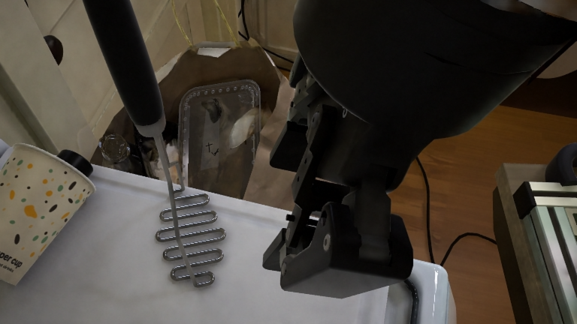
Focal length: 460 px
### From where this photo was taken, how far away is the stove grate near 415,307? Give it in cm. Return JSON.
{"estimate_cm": 46.7}

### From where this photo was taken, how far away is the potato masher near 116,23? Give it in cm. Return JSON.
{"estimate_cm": 23.4}

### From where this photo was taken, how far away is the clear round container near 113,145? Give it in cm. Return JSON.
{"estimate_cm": 68.9}

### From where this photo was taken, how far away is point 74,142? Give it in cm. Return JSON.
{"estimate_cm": 78.8}

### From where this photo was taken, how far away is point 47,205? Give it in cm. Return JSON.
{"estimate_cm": 41.8}

